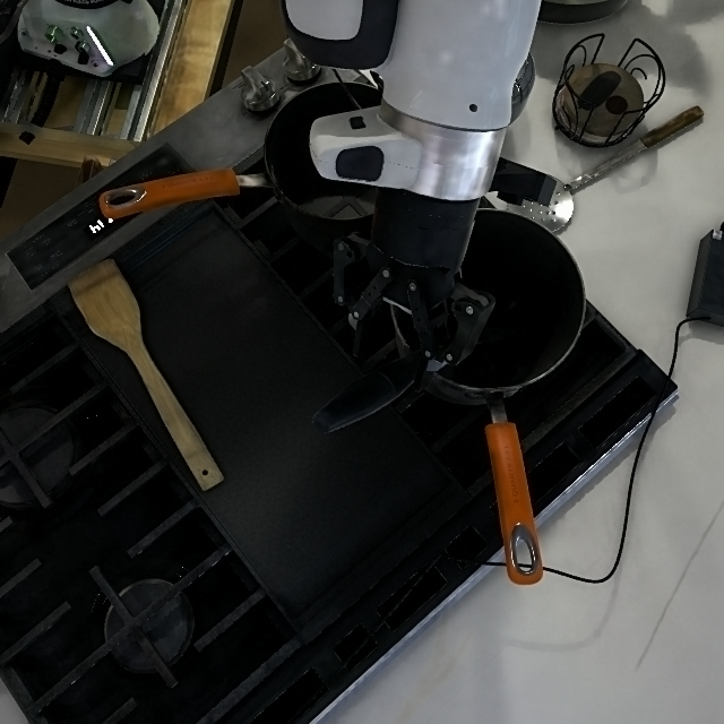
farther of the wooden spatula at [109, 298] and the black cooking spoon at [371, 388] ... the wooden spatula
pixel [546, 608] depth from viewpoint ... 73.4 cm
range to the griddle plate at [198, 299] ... 80.0 cm
